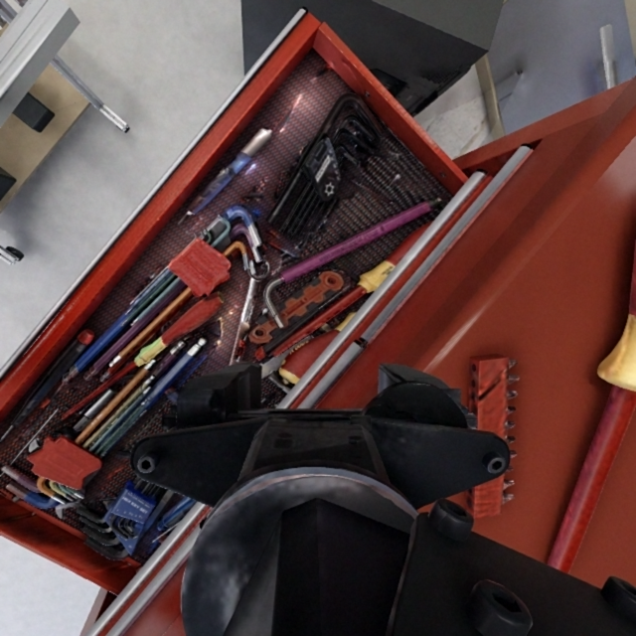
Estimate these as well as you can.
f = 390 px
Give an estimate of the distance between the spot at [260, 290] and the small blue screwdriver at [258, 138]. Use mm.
136
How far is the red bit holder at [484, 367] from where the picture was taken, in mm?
187
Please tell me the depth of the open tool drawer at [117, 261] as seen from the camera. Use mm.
319
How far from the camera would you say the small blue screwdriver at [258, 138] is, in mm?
345
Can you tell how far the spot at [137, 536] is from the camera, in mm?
374
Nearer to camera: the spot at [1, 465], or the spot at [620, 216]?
spot at [620, 216]
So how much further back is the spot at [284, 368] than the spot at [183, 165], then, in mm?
56
